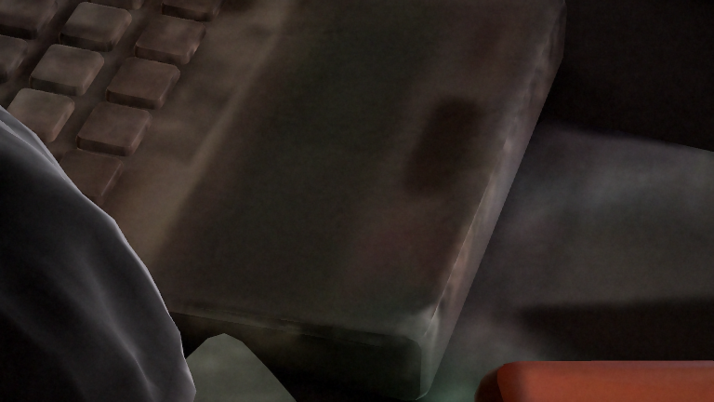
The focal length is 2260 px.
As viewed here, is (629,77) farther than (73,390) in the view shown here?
Yes

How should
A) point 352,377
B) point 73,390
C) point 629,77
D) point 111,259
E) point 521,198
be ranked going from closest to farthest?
point 73,390 → point 111,259 → point 352,377 → point 521,198 → point 629,77

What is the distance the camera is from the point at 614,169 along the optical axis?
1.632ft

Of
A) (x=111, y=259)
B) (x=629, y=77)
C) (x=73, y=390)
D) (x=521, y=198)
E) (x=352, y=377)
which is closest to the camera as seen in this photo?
(x=73, y=390)

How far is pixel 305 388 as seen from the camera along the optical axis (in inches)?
17.68

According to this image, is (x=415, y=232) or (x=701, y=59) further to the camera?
(x=701, y=59)

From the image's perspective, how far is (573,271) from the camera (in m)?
0.47

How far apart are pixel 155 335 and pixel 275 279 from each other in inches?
3.58

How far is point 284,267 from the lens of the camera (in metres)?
0.45

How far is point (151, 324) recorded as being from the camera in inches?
14.21

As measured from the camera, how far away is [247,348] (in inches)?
17.28

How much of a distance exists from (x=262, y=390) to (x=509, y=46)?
11.3cm

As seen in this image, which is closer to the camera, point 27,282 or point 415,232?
point 27,282

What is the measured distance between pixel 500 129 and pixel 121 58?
90mm

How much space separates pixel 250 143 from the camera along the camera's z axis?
48.4cm

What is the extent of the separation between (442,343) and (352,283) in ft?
0.07

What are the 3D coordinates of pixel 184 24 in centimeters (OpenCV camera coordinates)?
(-3.9, -4.0, 51.3)

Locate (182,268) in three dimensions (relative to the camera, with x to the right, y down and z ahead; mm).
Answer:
(-35, 14, 455)

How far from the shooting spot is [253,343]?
1.464 feet

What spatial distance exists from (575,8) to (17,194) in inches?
9.43

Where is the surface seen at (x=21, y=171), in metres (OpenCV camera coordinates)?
(-0.050, -0.004, 0.338)

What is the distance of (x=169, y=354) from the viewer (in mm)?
362

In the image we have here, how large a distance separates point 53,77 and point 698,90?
5.82 inches
